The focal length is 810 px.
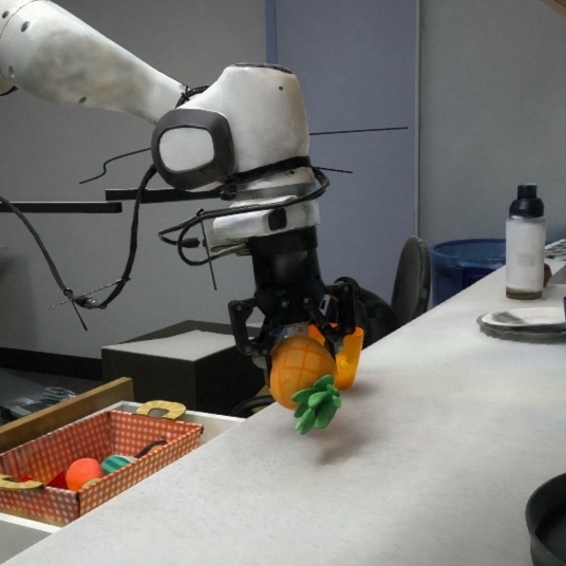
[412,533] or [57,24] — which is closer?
[412,533]

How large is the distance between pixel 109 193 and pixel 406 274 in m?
0.779

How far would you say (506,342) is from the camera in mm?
1300

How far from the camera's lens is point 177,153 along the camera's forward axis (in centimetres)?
87.7

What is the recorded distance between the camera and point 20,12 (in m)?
0.947

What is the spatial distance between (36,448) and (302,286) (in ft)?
1.534

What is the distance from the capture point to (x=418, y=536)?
2.188ft

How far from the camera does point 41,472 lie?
3.613 ft

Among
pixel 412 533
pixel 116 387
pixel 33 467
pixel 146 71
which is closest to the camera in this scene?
pixel 412 533

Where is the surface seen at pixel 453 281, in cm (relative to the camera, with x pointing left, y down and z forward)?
(-58.1, -0.5, 274.0)

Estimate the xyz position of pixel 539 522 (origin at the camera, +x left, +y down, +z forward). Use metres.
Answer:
(-0.211, 0.197, 0.653)

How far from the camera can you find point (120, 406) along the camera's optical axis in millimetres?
1274

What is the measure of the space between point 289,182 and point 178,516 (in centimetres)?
35.6

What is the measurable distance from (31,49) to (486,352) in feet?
2.537

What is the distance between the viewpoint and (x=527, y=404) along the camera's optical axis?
3.250ft

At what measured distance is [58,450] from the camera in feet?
3.719

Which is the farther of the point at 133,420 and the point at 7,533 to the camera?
the point at 133,420
